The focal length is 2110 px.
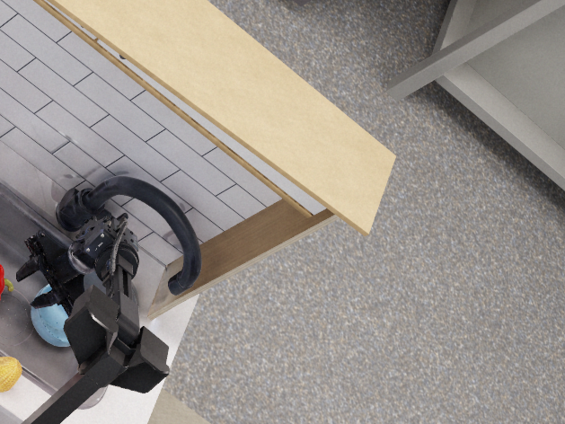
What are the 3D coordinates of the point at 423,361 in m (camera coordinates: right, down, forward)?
(0.240, 0.255, 3.598)

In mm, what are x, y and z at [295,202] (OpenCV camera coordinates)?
(15, -10, 2299)

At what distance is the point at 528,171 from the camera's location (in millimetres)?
3951

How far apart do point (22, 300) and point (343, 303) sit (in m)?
1.117

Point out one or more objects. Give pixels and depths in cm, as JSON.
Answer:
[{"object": "yellow corn", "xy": [10, 370], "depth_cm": 231.9}]

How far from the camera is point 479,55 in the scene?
374.4cm

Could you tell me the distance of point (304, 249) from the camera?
3.512 m

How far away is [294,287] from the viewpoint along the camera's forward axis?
3.467 m

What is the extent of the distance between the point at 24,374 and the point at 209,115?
42.5cm

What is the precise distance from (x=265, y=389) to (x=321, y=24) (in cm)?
72.8

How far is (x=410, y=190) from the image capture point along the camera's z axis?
12.230 ft

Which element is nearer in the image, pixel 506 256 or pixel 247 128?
pixel 247 128

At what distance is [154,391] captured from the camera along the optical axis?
248.3 centimetres

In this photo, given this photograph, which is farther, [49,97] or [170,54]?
[49,97]

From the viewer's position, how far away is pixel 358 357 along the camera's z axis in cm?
350.5

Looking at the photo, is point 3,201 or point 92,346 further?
point 3,201

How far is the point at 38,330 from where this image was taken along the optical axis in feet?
8.093

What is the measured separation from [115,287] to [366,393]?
1423mm
